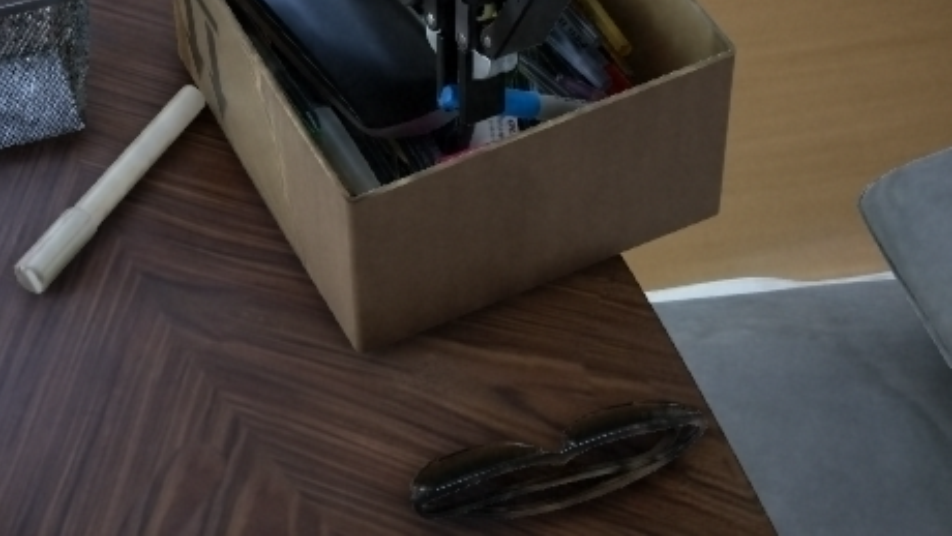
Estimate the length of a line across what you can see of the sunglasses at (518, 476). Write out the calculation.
True size: about 13.7 cm
Opposite edges: (413, 507), (705, 422)
Size in pixels = sqrt((705 - 413)^2 + (507 - 422)^2) = 304 px
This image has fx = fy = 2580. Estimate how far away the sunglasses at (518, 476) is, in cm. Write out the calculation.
Distance from the camera = focal length * true size / size in pixels = 2580 * 13.7 / 304 = 116.3 cm
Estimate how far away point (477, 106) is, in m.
1.154
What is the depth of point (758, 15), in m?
2.756
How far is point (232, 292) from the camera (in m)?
1.237
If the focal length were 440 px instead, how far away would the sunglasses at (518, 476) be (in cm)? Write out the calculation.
Distance from the camera = focal length * true size / size in pixels = 440 * 13.7 / 304 = 19.8 cm
